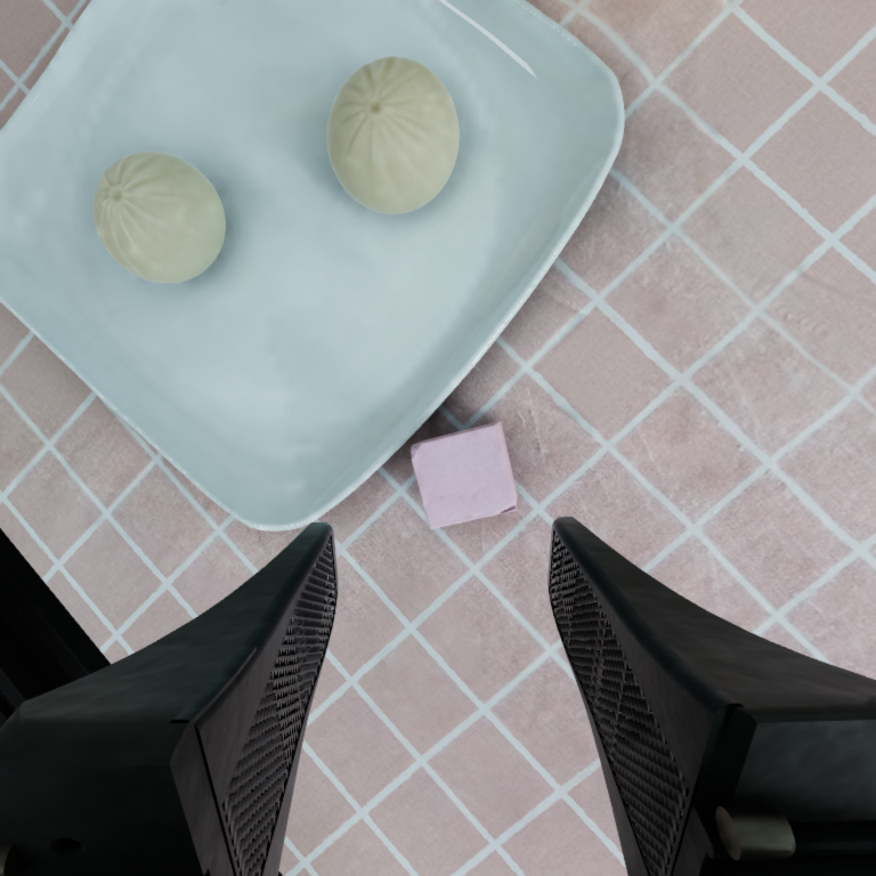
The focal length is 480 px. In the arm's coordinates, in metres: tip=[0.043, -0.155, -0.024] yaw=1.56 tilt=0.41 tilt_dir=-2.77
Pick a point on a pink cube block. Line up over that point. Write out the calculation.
Pink cube block: at (472, 471)
Where the gripper would land: (465, 511)
Offset right in the picture ≈ 0.003 m
Offset up in the picture ≈ 0.015 m
Picture right, in the arm's axes = (cos(yaw), sin(yaw)) = (cos(1.56), sin(1.56)) = (0.011, 1.000)
Picture up, in the arm's axes = (-sin(yaw), cos(yaw)) = (-1.000, 0.011)
Move = offset right × picture right + offset up × picture up = 0.003 × (0.011, 1.000) + 0.015 × (-1.000, 0.011) = (-0.015, 0.003) m
New position = tip + move = (0.043, -0.155) + (-0.015, 0.003) = (0.028, -0.152) m
Distance to move = √((-0.015)² + 0.003²) = 0.015 m
Lined up before the move (within 0.02 m)? 0.015 < 0.02, so yes
